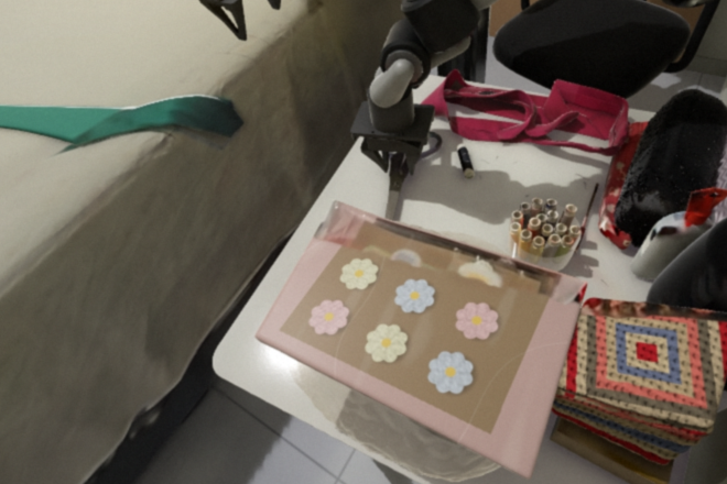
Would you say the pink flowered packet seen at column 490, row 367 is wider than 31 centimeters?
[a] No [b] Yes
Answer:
[a]
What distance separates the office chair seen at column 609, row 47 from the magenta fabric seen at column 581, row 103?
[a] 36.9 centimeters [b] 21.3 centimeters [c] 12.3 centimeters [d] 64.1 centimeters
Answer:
[d]
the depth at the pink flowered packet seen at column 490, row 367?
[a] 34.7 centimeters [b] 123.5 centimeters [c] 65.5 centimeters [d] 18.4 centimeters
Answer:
[a]
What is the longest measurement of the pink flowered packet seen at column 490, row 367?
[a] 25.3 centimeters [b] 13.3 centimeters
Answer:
[a]
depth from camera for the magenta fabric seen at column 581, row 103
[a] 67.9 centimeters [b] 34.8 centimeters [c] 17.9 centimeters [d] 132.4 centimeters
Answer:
[a]
